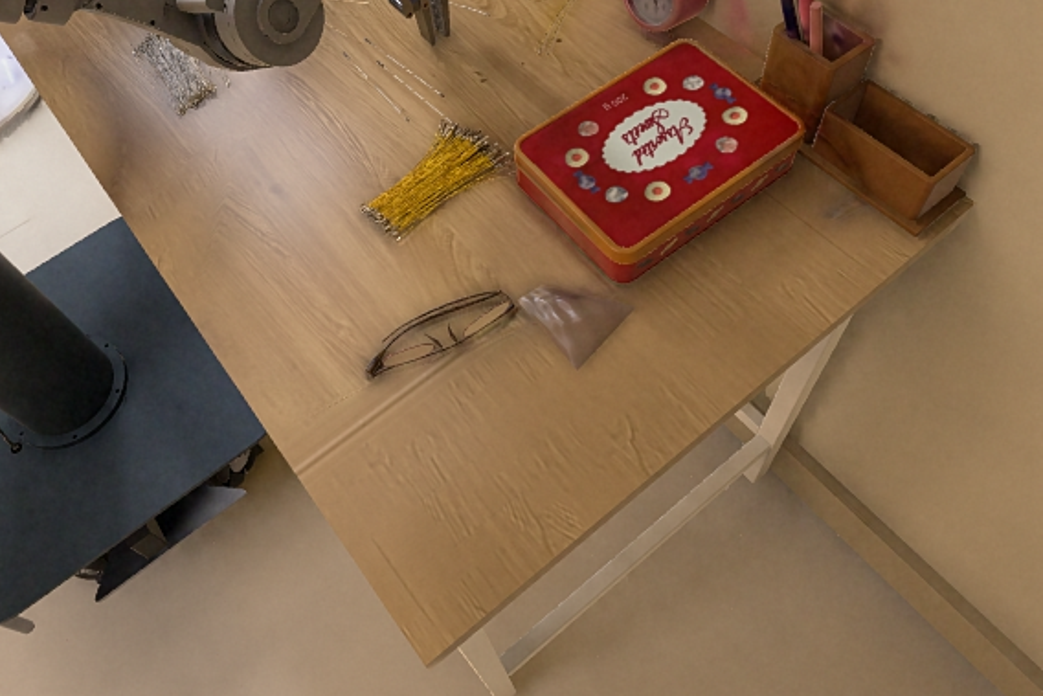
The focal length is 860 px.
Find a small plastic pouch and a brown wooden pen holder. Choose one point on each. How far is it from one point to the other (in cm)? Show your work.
Small plastic pouch: at (560, 320), depth: about 73.3 cm
Brown wooden pen holder: at (852, 145), depth: about 75.1 cm
Offset across the image: about 29.9 cm
Depth offset = 75.1 - 73.3 = 1.8 cm
Distance = sqrt(offset across the image^2 + depth offset^2) = sqrt(29.9^2 + 1.8^2) = 30.0 cm
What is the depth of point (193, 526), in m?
1.318
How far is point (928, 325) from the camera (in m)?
0.903
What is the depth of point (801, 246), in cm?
75.3
